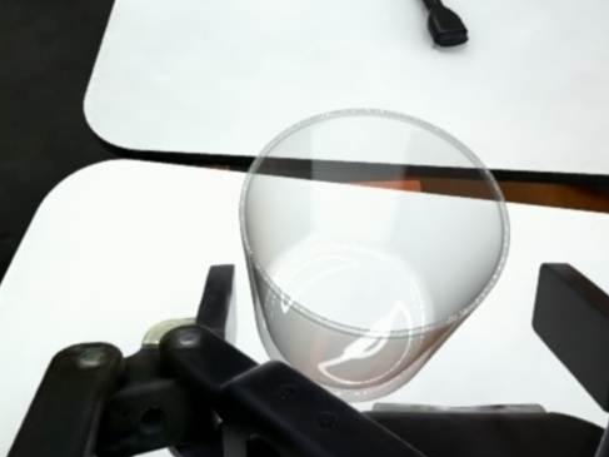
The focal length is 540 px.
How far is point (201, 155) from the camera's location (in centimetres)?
28.7

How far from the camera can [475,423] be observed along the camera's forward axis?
9.4 cm

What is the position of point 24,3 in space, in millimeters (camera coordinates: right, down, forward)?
(-725, -583, 1295)

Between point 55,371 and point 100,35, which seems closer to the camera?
point 55,371

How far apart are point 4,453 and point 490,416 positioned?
19.6cm

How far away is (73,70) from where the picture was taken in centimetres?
117.8

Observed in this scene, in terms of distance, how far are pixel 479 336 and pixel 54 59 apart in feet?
4.080

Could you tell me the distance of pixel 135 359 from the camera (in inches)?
4.40

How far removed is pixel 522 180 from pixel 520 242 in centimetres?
4.5

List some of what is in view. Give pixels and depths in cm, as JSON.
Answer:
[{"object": "clear cup", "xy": [420, 208], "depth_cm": 21.7}]

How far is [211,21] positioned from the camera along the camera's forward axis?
340 millimetres

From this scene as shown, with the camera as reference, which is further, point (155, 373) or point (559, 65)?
point (559, 65)

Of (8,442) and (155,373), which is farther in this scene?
(8,442)

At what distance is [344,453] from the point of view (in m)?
0.077

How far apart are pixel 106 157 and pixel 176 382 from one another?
1.040 metres

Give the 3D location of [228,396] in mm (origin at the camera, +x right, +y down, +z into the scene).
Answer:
(-13, 28, 91)

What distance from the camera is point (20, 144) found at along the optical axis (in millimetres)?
1065

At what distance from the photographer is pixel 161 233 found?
0.855 ft
